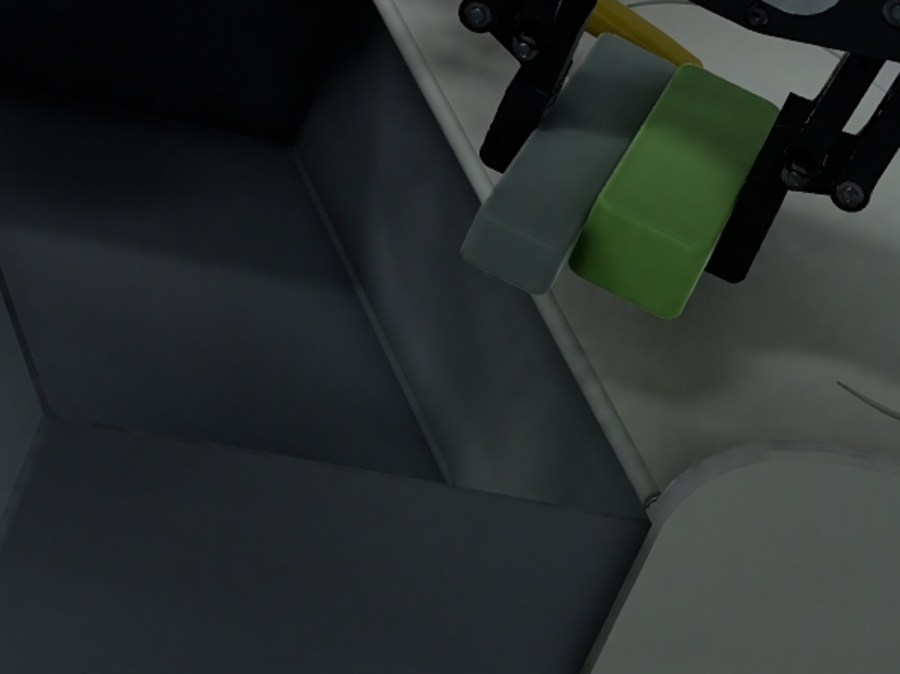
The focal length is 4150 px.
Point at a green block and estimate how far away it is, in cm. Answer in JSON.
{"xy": [618, 163], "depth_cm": 74.5}
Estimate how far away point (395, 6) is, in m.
0.862
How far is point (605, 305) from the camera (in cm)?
77.3
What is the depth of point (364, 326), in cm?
87.3
